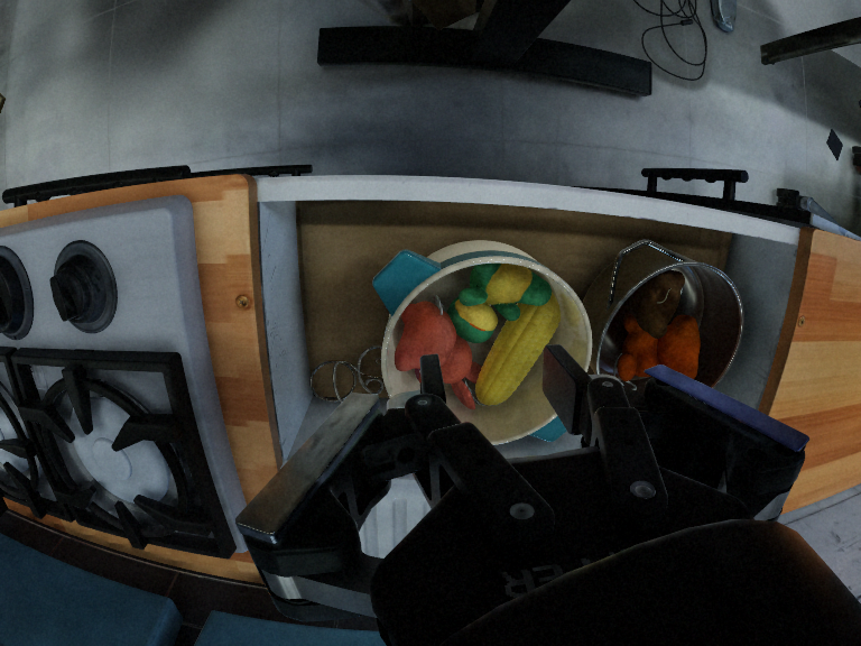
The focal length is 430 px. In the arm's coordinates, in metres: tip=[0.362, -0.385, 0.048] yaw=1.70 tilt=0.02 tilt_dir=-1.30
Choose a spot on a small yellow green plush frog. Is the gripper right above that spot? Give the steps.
Small yellow green plush frog: at (474, 319)
Spot straight below the gripper: (466, 304)
Error right in the image: about 0.004 m
Error up in the image: about -0.009 m
Image right, in the arm's axes = (cos(yaw), sin(yaw)) = (cos(1.70), sin(1.70)) = (-0.129, 0.992)
Image up, in the arm's axes = (-sin(yaw), cos(yaw)) = (-0.992, -0.129)
Move = error right * image right + error up * image up = 0.004 * (-0.129, 0.992) + (-0.009) * (-0.992, -0.129) = (0.008, 0.005) m
New position = tip + move = (0.362, -0.385) + (0.008, 0.005) = (0.370, -0.380) m
Distance to move = sqrt(0.008^2 + 0.005^2) = 0.009 m
Lined up (within 0.02 m)? 0.009 < 0.02, so yes
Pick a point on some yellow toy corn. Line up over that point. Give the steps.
Yellow toy corn: at (530, 343)
Spot straight below the gripper: (466, 304)
Error right in the image: about 0.040 m
Error up in the image: about -0.027 m
Image right, in the arm's axes = (cos(yaw), sin(yaw)) = (cos(1.70), sin(1.70)) = (-0.129, 0.992)
Image up, in the arm's axes = (-sin(yaw), cos(yaw)) = (-0.992, -0.129)
Move = error right * image right + error up * image up = 0.040 * (-0.129, 0.992) + (-0.027) * (-0.992, -0.129) = (0.022, 0.043) m
New position = tip + move = (0.362, -0.385) + (0.022, 0.043) = (0.384, -0.342) m
Distance to move = sqrt(0.022^2 + 0.043^2) = 0.048 m
Lined up already (within 0.02 m)? 0.048 >= 0.02, so no
